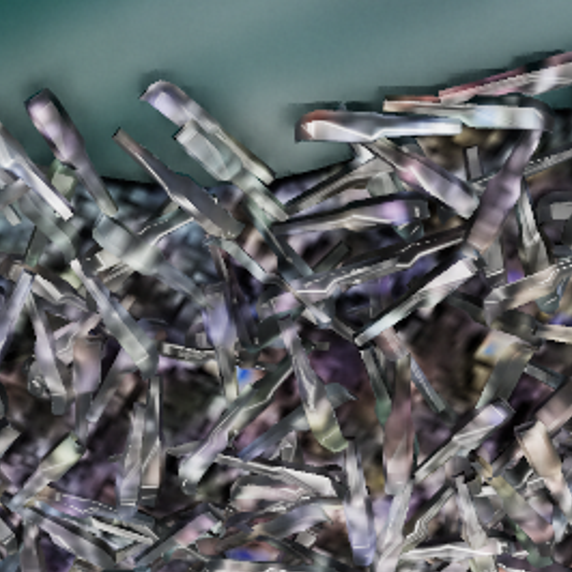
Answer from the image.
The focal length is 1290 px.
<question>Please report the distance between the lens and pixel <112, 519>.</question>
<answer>approximately 13.7 cm</answer>
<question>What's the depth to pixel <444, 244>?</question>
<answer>approximately 11.8 cm</answer>
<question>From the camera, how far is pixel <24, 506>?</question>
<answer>approximately 13.5 cm</answer>
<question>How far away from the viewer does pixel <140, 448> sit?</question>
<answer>approximately 12.8 cm</answer>
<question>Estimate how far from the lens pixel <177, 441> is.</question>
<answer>approximately 13.1 cm</answer>
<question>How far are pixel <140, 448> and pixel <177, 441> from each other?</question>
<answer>approximately 0.4 cm</answer>
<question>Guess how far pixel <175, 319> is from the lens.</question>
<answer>approximately 12.5 cm</answer>
